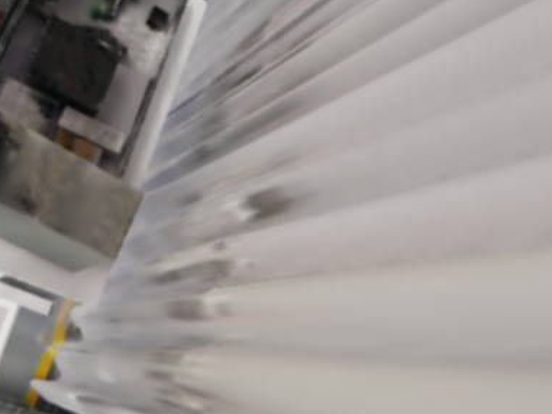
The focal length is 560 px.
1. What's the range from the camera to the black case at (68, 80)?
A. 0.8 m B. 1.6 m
B
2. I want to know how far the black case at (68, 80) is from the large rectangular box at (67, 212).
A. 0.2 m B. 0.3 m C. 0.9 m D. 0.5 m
D
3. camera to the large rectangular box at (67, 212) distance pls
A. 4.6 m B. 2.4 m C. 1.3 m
C
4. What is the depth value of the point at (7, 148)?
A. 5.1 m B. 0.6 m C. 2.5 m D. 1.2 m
D
